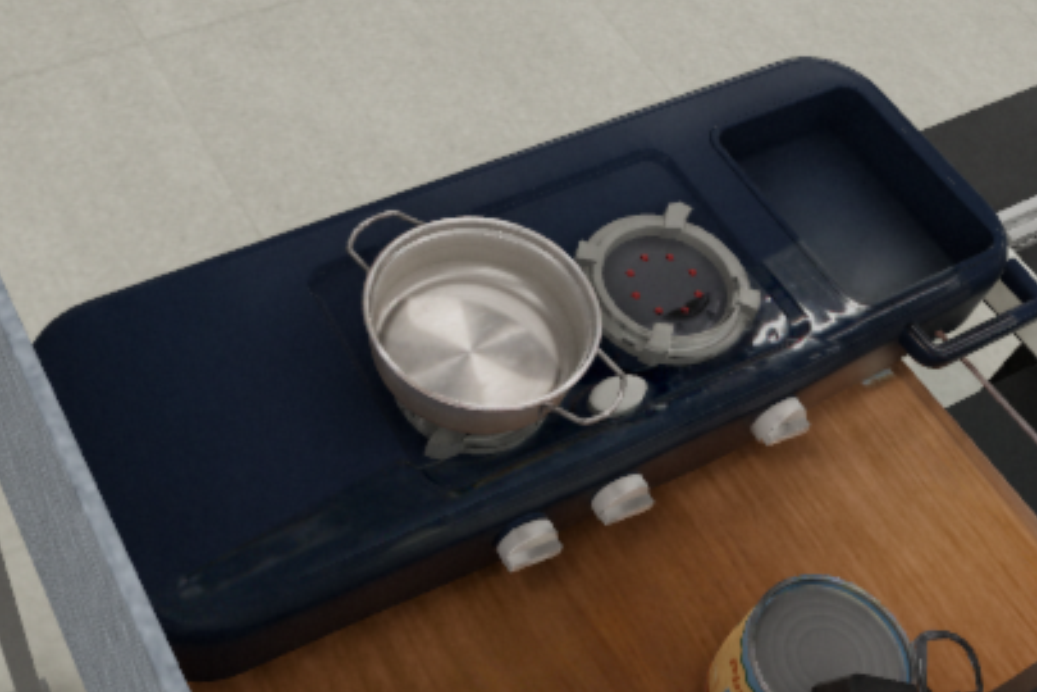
Prompt: Give your best guess for how wide the silver metal pot is. In meters, please.
Response: 0.100

Prompt: How far does the camera sit from the silver metal pot in meters?
Response: 0.590

